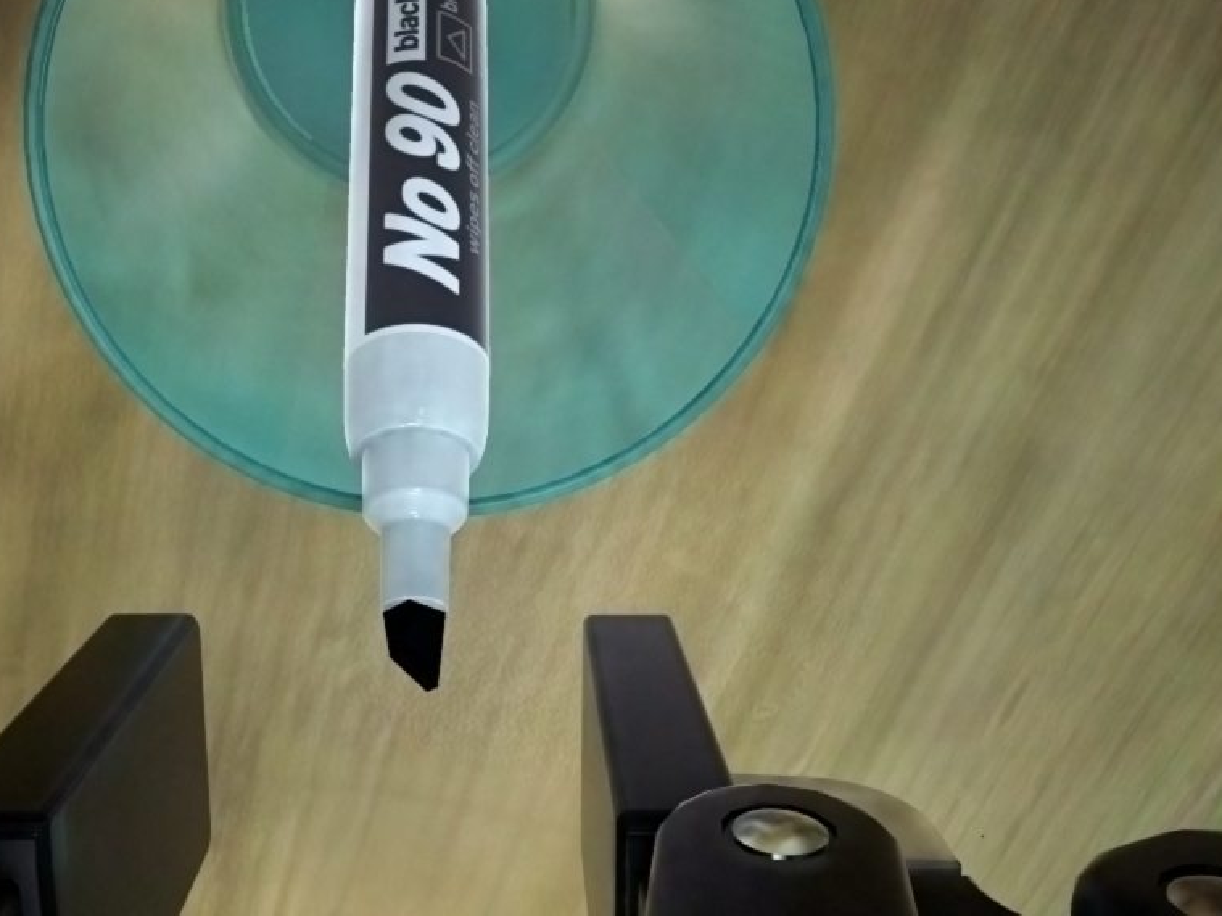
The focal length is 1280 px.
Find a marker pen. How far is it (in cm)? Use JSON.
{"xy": [401, 243], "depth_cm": 14.1}
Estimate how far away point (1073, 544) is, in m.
0.262
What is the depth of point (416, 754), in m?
0.270
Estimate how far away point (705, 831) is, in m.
0.061
